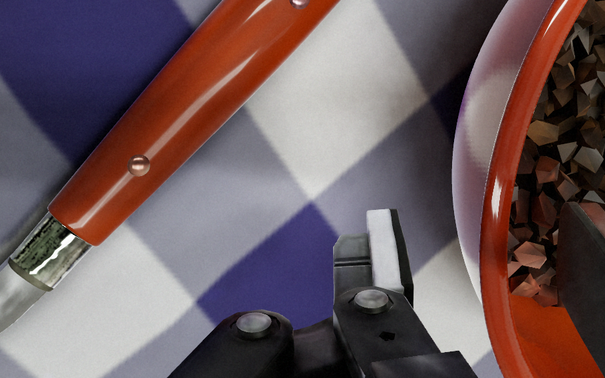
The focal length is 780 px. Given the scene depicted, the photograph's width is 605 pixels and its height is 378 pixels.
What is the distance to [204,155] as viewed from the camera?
0.615 feet

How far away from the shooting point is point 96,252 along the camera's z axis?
0.18 m

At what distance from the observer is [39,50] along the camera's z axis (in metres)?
0.17

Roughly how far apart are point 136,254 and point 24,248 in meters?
0.03

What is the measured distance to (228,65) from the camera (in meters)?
0.17

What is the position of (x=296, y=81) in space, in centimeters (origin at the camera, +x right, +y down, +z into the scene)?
(-0.1, -2.6, 19.1)

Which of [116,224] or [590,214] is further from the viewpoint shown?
[116,224]

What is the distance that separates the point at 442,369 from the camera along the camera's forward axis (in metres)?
0.10

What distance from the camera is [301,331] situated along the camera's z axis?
0.408 ft

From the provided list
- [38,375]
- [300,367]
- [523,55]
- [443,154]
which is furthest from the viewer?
[443,154]

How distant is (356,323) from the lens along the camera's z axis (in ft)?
0.38

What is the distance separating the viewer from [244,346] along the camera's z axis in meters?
0.11

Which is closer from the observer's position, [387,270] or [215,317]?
[387,270]

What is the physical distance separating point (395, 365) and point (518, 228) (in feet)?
0.42

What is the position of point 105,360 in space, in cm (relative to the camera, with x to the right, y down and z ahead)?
(-4.9, 4.3, 19.4)

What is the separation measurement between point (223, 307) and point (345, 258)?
0.212 feet
